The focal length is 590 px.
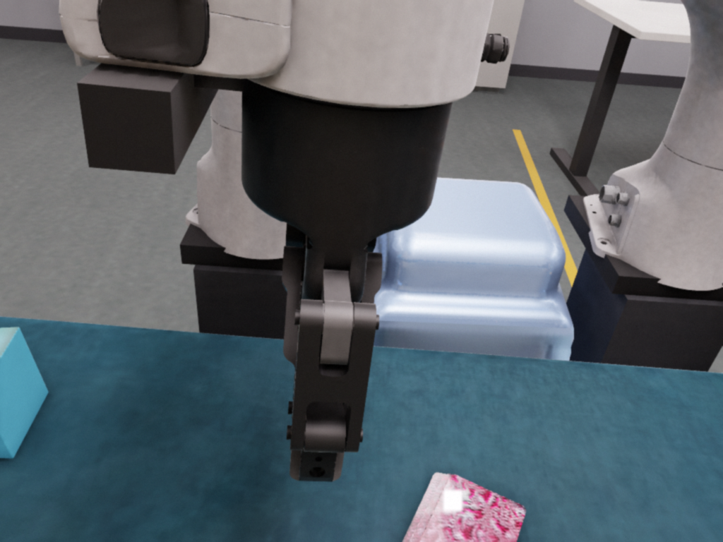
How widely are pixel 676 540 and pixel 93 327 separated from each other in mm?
527

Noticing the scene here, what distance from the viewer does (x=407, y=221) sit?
0.21 metres

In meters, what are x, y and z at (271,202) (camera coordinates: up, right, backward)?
(0.024, -0.031, -0.203)

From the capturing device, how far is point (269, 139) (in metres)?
0.19

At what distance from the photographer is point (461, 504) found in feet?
1.38

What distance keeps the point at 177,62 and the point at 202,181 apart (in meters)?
0.50

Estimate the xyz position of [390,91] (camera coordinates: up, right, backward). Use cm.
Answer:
(5.2, 0.8, -17.0)

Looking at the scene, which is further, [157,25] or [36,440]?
[36,440]

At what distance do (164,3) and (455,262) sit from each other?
0.56 metres

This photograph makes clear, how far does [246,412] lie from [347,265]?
1.065 ft

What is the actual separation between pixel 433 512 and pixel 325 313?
0.29 m

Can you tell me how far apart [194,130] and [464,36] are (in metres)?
0.10

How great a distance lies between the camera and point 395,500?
1.437 ft

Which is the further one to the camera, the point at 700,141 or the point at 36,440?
the point at 700,141

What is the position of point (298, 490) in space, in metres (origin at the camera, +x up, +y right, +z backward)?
(-0.164, -0.047, -0.438)

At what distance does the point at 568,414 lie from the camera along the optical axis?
52.3 cm

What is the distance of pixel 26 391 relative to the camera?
459 mm

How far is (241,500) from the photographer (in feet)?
1.40

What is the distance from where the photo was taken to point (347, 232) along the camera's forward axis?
201 mm

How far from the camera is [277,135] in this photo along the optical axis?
0.619 feet

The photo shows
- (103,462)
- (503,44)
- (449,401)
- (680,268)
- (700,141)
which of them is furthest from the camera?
(680,268)

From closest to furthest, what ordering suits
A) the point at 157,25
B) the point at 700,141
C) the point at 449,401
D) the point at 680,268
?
1. the point at 157,25
2. the point at 449,401
3. the point at 700,141
4. the point at 680,268

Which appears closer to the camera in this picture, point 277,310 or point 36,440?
point 36,440
